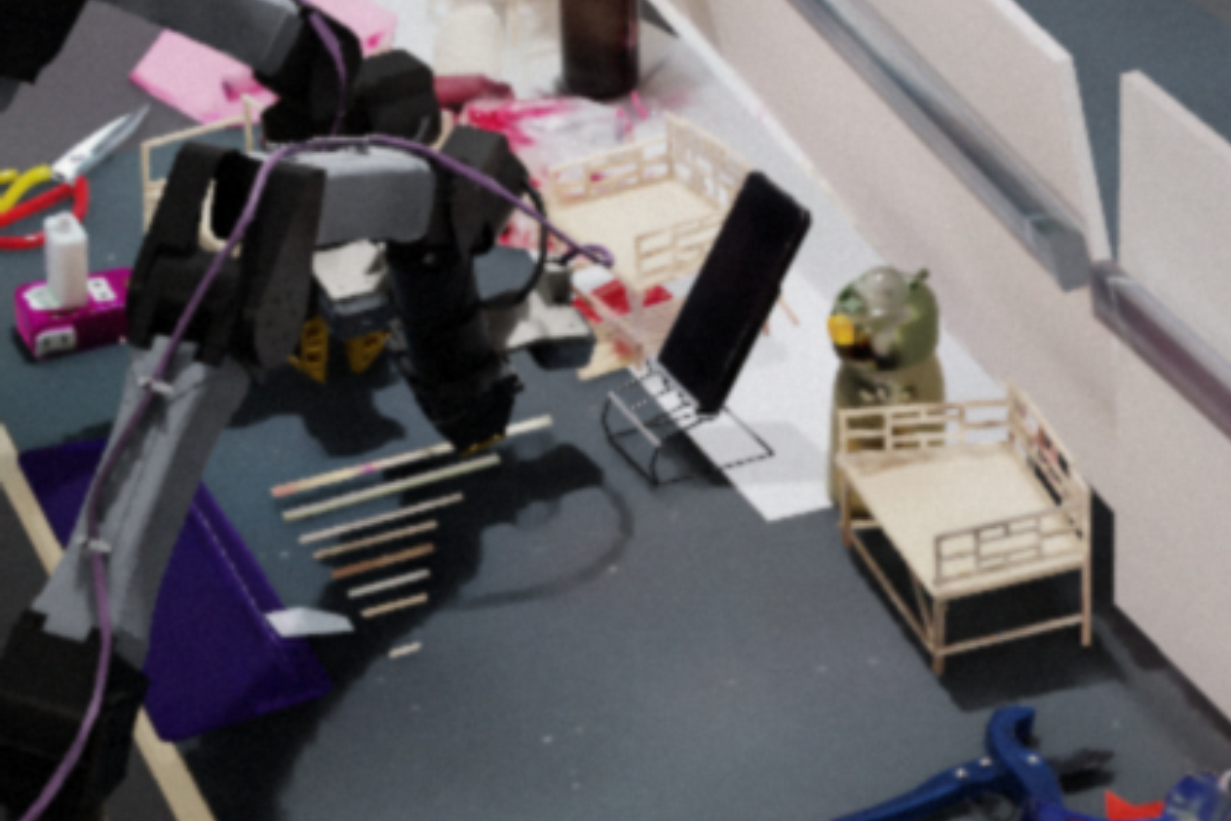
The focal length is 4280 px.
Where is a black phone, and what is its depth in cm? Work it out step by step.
Location: (738, 261)
Endpoints: (684, 390), (784, 190)
Span in the image = √((784 - 684)² + (390 - 190)²) = 224 px
Real span ≈ 15.8 cm
Depth = focal length · real span / span in the image = 4280 · 15.8 / 224 = 301.9 cm
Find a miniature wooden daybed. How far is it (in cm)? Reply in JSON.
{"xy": [989, 533], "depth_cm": 280.3}
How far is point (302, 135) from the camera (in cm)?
300.6
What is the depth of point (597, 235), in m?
3.139
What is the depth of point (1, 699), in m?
2.514
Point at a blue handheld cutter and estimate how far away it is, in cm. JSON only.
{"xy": [945, 787], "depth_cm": 264.9}
